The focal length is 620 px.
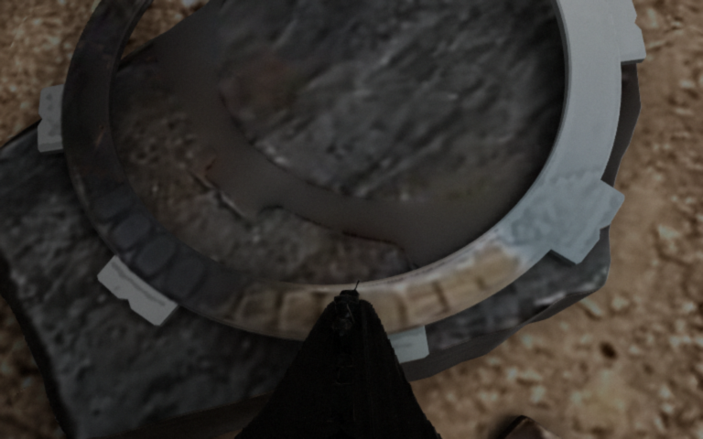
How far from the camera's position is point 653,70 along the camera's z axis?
0.156 metres

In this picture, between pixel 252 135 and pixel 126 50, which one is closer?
pixel 252 135

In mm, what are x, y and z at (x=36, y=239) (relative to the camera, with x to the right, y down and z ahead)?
(-60, 4, 119)

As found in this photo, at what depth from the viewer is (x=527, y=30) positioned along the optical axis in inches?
5.10

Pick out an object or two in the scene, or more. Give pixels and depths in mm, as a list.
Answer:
- broken clutch plate (589, 45): 117 mm

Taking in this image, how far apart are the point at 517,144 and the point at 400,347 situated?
4.6cm

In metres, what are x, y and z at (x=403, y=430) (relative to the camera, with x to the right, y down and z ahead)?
(0.005, 0.021, 0.061)

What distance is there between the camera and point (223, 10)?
0.452 feet

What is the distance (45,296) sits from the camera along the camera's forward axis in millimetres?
114

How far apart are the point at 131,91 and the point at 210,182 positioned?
3.0cm

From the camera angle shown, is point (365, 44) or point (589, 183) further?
point (365, 44)

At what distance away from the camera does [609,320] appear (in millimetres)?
139

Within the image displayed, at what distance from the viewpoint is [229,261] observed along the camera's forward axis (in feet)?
0.375

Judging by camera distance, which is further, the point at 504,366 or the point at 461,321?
the point at 504,366

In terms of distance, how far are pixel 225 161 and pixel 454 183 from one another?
0.045m

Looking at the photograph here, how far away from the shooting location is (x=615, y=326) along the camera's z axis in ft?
0.455

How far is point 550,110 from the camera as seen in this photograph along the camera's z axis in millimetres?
122

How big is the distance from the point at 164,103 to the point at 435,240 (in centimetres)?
6.3
